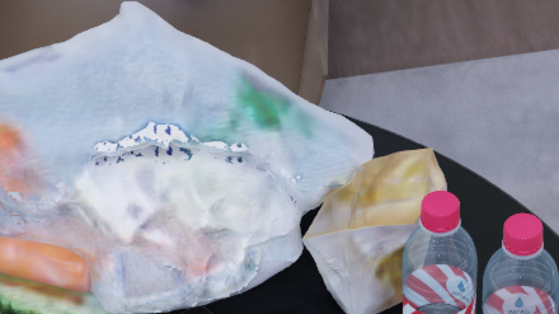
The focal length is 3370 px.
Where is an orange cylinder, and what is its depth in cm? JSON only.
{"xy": [69, 272], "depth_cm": 282.0}
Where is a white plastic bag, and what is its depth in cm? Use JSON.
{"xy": [102, 116], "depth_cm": 287.5}
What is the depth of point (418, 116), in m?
3.651
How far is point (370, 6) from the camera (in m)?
3.790
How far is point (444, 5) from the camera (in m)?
3.789
